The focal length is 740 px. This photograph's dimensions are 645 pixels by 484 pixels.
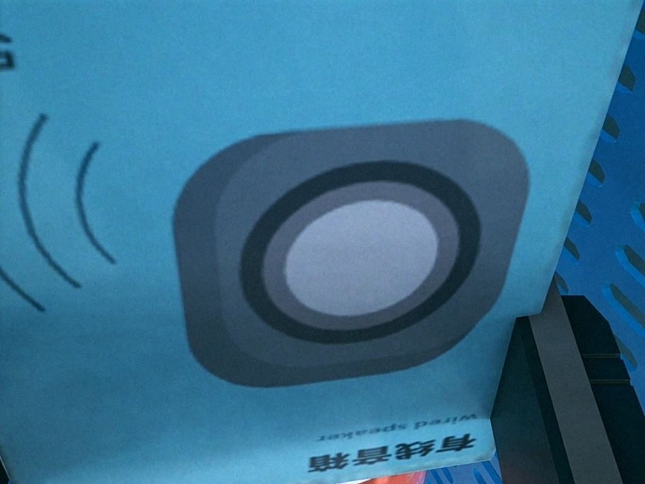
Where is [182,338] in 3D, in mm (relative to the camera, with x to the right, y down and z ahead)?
(-16, 11, 85)

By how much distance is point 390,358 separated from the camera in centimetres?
9.5

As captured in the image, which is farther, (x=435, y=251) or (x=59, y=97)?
(x=435, y=251)

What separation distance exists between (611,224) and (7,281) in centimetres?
8.1

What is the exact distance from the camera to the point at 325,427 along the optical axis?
10.2cm

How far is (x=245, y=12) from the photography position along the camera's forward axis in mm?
61

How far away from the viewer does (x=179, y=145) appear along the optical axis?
0.223ft

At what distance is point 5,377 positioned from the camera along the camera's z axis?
8.4 centimetres

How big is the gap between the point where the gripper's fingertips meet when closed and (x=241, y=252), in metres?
0.034

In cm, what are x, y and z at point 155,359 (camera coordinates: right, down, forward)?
(-2.0, 1.4, 8.7)

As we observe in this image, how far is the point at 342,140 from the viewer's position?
71mm

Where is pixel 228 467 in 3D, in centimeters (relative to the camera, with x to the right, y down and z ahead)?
(-1.3, 3.2, 10.4)

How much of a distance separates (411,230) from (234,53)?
0.095 feet

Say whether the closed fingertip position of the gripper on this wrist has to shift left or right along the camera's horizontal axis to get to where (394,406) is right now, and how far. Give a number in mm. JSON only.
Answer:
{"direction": "right", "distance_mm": 19}

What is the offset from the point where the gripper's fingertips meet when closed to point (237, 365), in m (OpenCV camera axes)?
(-0.001, 0.006, -0.021)

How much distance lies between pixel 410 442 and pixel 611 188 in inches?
1.83

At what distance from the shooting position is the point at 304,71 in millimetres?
65

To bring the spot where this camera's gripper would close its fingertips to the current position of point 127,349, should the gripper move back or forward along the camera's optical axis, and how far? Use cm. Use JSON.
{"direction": "back", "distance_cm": 2.7}

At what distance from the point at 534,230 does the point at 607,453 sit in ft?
0.083

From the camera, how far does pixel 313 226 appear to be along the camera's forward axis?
0.254ft

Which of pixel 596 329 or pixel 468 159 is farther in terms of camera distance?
pixel 596 329

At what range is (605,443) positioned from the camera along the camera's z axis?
0.080 m

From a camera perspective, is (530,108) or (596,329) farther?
(596,329)

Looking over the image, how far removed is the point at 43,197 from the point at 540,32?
4.8 cm
